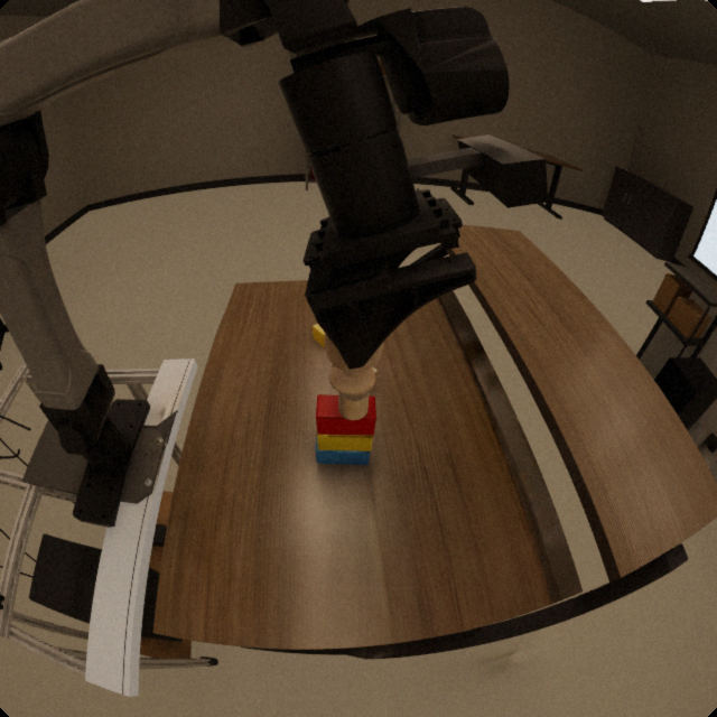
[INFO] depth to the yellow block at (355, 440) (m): 0.360
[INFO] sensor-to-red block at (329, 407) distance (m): 0.345
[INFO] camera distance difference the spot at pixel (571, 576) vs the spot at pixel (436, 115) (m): 0.122
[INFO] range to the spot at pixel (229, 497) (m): 0.351
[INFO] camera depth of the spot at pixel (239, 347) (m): 0.535
